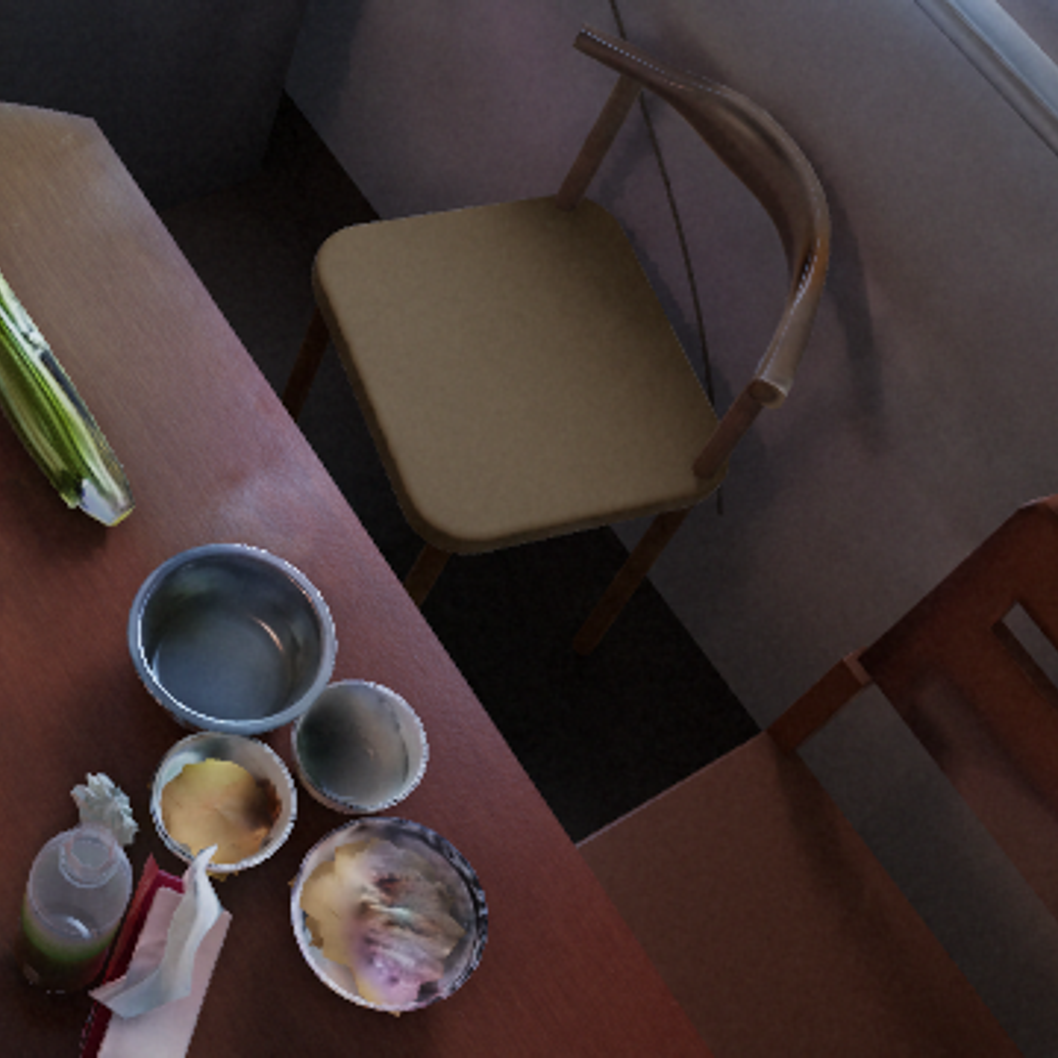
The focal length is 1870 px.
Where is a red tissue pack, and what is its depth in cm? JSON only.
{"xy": [160, 1012], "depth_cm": 132.3}
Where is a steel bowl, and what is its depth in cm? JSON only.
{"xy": [248, 656], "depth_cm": 156.5}
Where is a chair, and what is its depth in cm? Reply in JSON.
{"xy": [454, 348], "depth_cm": 215.7}
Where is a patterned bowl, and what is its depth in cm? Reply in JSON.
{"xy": [418, 918], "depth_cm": 143.8}
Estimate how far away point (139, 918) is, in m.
1.38
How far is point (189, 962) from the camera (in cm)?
126.9
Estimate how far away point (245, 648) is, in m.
1.57
